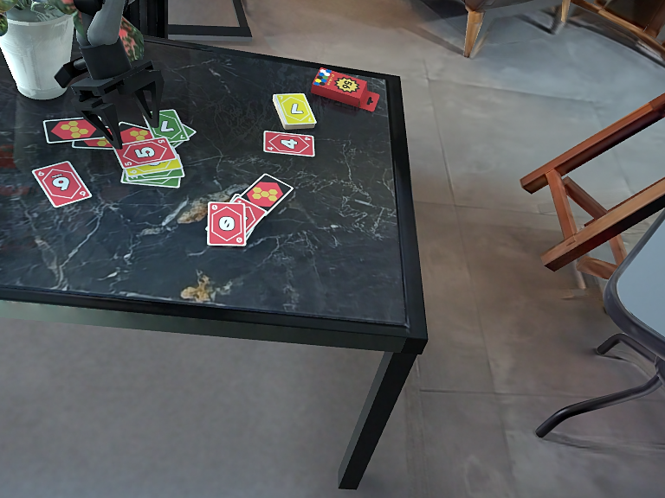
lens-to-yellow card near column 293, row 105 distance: 130.8 cm.
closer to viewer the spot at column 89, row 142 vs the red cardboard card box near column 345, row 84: The spot at column 89, row 142.
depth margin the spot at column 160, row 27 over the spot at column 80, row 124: 36.8 cm.
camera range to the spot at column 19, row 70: 117.0 cm.
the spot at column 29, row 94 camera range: 121.3 cm.
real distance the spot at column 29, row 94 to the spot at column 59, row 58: 9.2 cm.
